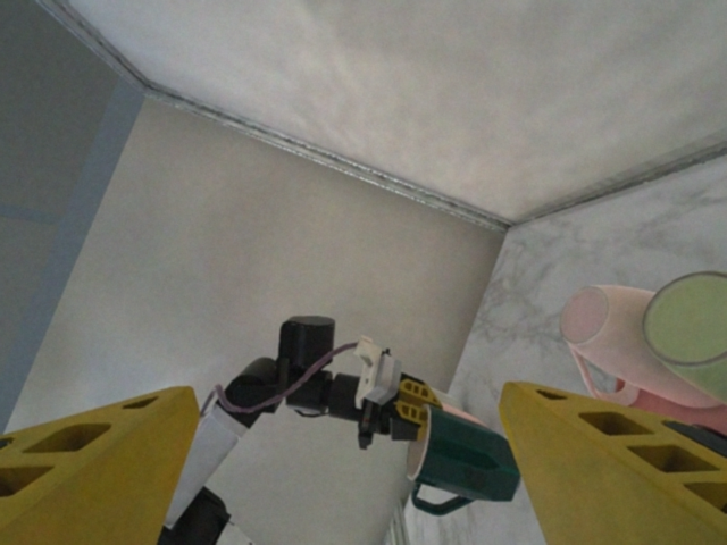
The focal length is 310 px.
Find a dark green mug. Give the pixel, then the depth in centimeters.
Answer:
[474,446], 33.3 centimeters

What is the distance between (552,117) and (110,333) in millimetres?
1014

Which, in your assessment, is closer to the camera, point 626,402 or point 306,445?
point 626,402

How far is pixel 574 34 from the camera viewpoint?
27.6 centimetres

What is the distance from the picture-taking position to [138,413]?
7.1 cm

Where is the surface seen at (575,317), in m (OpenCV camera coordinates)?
(0.184, 0.039, 0.266)

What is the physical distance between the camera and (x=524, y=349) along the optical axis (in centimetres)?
49.8

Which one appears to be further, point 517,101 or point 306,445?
point 306,445

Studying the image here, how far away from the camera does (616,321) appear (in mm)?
228

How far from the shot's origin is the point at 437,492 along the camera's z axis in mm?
596

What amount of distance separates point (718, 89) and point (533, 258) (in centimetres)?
33.1

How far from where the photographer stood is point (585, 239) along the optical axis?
17.85 inches

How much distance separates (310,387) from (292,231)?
1.567 feet

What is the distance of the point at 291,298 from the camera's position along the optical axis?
780mm

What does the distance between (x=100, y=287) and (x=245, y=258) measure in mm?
371

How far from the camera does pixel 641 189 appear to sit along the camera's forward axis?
1.268ft

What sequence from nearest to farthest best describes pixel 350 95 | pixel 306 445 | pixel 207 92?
pixel 350 95 < pixel 207 92 < pixel 306 445

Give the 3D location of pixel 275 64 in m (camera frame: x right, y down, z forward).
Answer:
(-0.141, -0.334, 0.491)
